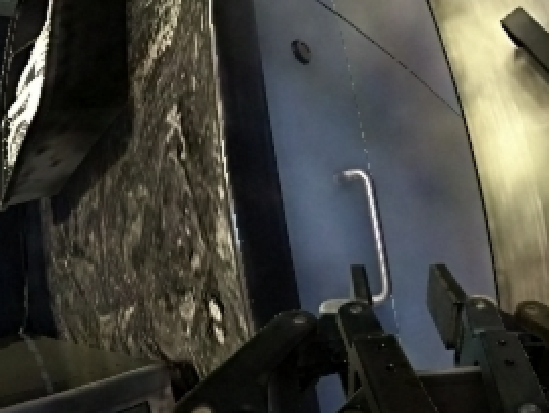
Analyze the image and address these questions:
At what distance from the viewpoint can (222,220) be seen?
201mm

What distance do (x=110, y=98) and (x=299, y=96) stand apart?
148 mm

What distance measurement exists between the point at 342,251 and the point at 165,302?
140 mm

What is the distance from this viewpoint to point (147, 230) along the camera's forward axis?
25.5 centimetres

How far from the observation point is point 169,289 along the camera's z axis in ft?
0.780

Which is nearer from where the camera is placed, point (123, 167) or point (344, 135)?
point (123, 167)

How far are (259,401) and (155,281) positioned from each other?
18.8 centimetres

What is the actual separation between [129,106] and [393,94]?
0.330m

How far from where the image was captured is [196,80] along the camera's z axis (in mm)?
220

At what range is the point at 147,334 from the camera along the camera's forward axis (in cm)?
26.2

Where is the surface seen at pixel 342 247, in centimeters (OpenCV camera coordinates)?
(5.4, 3.2, 29.3)

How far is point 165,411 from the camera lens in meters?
0.200

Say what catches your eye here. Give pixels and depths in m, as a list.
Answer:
- black tray (72, 98): 0.239 m

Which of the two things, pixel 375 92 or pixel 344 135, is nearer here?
pixel 344 135

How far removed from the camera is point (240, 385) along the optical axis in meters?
0.085

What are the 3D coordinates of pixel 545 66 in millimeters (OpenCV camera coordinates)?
(584, -331, 644)

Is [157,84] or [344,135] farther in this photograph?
[344,135]

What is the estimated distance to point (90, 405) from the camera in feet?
0.548
